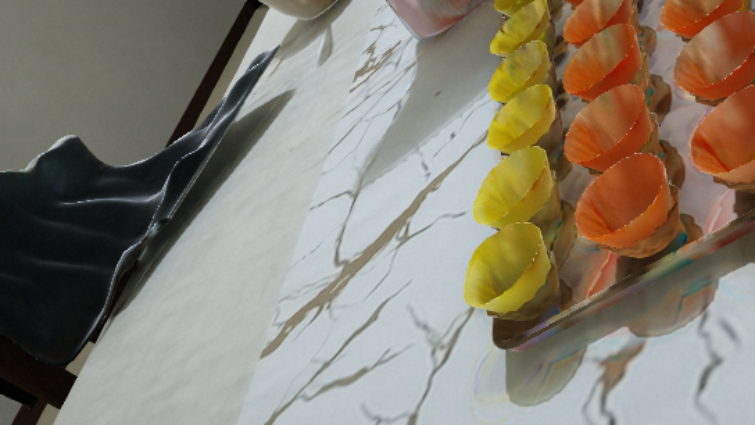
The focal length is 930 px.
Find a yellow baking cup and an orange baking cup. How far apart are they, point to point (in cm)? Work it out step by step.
Yellow baking cup: at (515, 177), depth ≈ 44.7 cm
Orange baking cup: at (618, 135), depth ≈ 42.4 cm
Gap in the image plane ≈ 4.8 cm
Depth gap = 44.7 - 42.4 = 2.3 cm
Distance = √(gap in the image plane² + depth gap²) = √(4.8² + 2.3²) = 5.3 cm
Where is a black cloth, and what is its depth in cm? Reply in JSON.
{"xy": [89, 215], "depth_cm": 97.5}
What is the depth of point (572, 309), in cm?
36.7
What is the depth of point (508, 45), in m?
0.568
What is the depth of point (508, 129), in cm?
49.1
